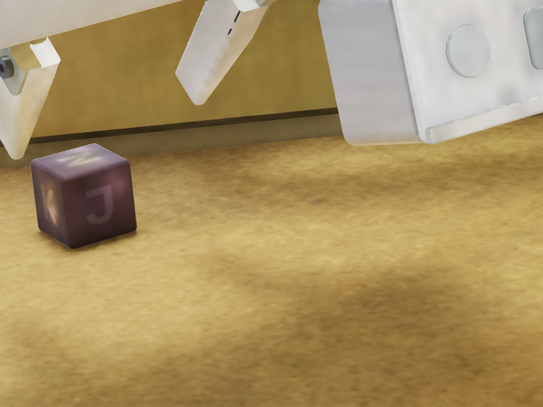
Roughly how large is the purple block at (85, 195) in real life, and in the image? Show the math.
Actual span ≈ 4.2 cm
Endpoints: (35, 202), (132, 190)
Span in pixels = √((132 - 35)² + (202 - 190)²) = 98 px
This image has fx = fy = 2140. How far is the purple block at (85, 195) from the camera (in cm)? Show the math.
Depth = focal length · actual span / span in pixels = 2140 · 4.2 / 98 = 91.7 cm
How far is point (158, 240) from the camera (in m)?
0.87
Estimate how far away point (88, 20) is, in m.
0.71
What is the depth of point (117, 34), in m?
0.96
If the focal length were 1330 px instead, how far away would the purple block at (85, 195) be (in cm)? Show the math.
Depth = focal length · actual span / span in pixels = 1330 · 4.2 / 98 = 57.0 cm
